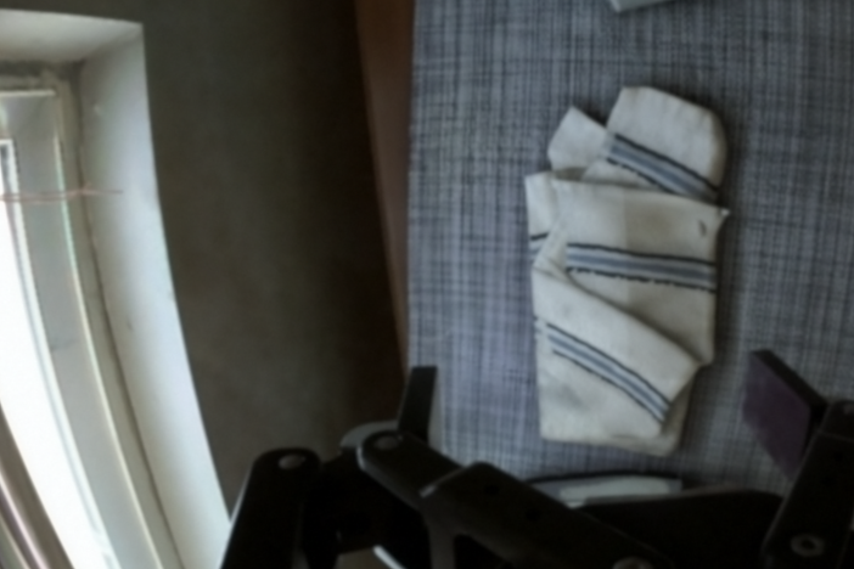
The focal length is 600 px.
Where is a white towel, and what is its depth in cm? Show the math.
Pixel: (625, 299)
Endpoints: (531, 275), (715, 268)
Size in pixels = √((715 − 531)² + (275 − 268)²) = 184 px
Real size ≈ 10.5 cm
Depth = focal length × real size ÷ size in pixels = 600 × 10.5 ÷ 184 = 34.2 cm
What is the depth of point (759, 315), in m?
0.307
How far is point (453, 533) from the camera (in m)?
0.092
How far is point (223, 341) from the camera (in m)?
0.353
